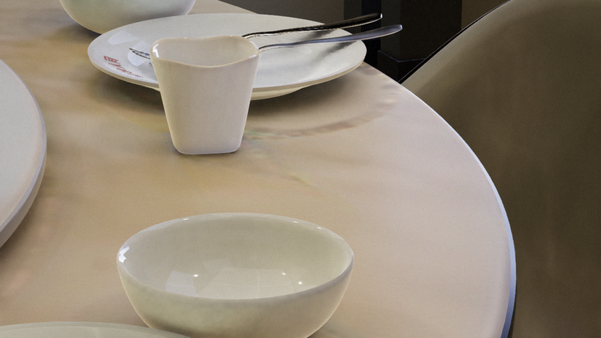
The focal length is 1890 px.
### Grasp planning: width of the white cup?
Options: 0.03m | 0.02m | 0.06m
0.06m

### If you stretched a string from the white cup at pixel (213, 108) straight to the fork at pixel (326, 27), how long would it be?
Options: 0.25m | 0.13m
0.25m

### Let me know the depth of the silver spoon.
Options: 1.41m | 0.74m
1.41m

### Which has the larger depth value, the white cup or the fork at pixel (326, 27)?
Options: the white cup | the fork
the fork

